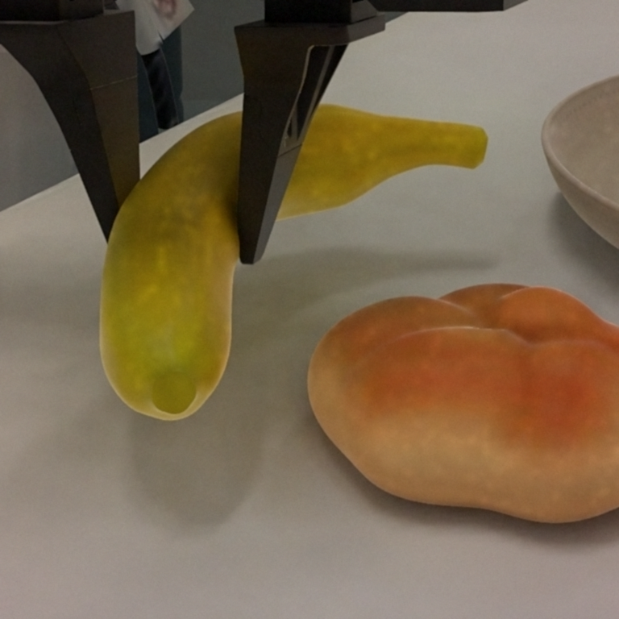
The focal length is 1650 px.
Looking through the camera, the surface at (505, 373) is about 0.398 m away.
The actual distance between the surface at (585, 334) and the yellow banana at pixel (145, 360) is close to 0.112 m.
The surface at (505, 373) and the surface at (455, 456) are 0.024 m apart.
The distance between the lens and the surface at (455, 456) is 0.392 m.
Relative to the camera, the yellow banana at pixel (145, 360) sits at a depth of 0.386 m.
The camera depth at the surface at (151, 249) is 0.422 m.
